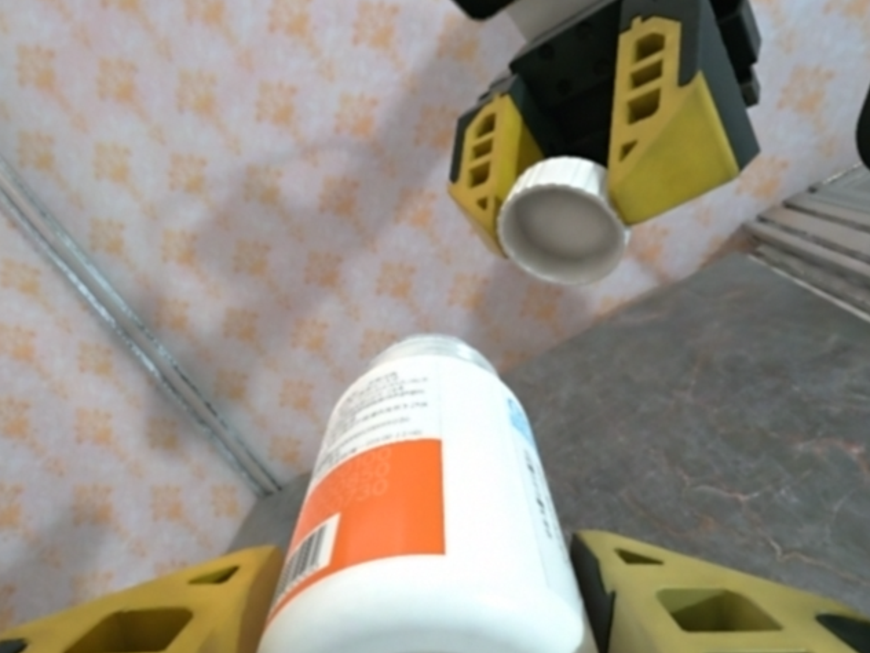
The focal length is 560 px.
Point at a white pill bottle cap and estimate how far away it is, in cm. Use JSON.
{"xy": [536, 227], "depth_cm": 19.6}
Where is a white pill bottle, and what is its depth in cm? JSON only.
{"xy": [459, 565], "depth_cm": 6.1}
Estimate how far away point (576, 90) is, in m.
0.22
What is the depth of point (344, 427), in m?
0.10
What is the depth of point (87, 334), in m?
0.71
